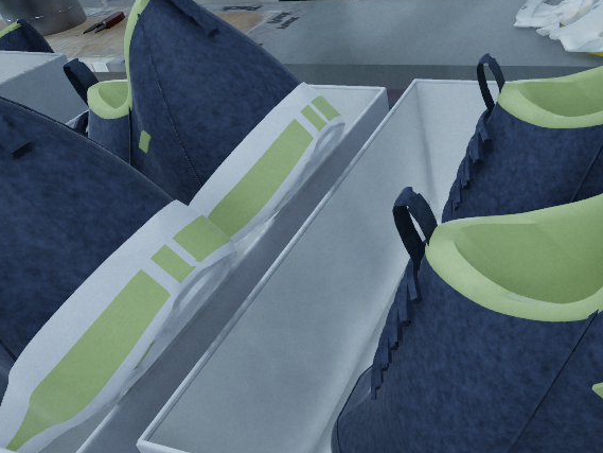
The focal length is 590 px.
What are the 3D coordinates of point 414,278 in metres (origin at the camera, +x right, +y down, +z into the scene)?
(0.039, 0.018, 0.197)

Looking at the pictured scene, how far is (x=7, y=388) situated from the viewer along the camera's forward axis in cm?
27.0

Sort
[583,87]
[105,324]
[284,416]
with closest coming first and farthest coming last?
[105,324], [583,87], [284,416]

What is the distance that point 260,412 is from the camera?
0.28 m

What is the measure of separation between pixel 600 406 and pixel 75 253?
0.568ft

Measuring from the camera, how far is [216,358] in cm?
24.5

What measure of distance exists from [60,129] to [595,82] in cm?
22.8

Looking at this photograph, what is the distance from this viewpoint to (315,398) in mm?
326

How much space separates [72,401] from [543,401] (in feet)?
0.54

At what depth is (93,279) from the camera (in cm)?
21.6

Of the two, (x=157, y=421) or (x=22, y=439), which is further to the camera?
(x=22, y=439)

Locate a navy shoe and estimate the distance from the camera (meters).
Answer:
(47, 236), 0.216 meters

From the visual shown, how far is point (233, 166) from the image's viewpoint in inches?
11.67

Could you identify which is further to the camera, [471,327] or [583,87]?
[583,87]

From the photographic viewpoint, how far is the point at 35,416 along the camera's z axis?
0.27 m

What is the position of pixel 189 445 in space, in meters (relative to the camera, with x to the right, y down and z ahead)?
(-0.040, 0.082, 0.236)

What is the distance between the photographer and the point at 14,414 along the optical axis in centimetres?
28.2

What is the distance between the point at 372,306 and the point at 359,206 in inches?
2.90

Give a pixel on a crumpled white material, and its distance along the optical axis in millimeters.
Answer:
(590,25), 625 millimeters
